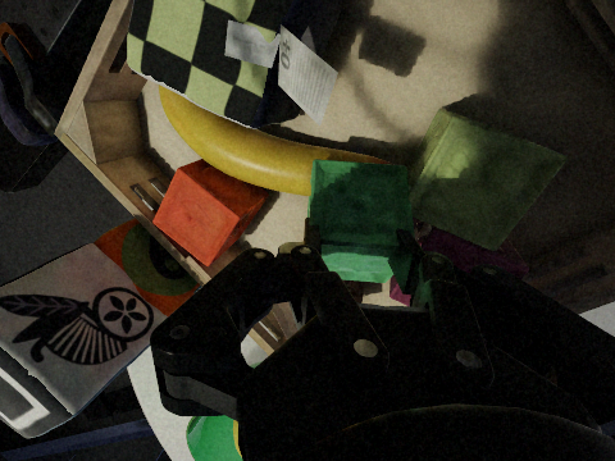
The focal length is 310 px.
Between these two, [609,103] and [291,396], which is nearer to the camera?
[291,396]

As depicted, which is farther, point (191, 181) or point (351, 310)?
point (191, 181)

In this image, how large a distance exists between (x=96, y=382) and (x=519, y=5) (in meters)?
0.308

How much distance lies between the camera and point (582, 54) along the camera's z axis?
0.168 metres

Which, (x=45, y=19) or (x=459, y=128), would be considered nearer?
(x=459, y=128)

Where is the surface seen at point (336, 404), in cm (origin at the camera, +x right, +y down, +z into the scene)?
(0.6, 3.9, 7.0)

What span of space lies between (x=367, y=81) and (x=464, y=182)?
90 millimetres

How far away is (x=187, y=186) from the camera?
0.667 ft

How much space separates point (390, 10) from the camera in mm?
180

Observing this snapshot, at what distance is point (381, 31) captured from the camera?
185mm

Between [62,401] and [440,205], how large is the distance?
0.225m

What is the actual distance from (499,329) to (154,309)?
208mm

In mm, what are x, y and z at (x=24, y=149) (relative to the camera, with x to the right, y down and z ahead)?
(-340, -98, 352)

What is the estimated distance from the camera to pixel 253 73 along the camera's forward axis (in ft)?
0.443

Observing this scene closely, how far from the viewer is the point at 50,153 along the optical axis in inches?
14.10

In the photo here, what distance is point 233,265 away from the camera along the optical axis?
0.370 feet

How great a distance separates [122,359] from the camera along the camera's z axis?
18.5 centimetres

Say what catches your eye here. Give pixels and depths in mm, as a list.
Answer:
- orange block (192, 219): 214 mm
- lime block (475, 167): 156 mm
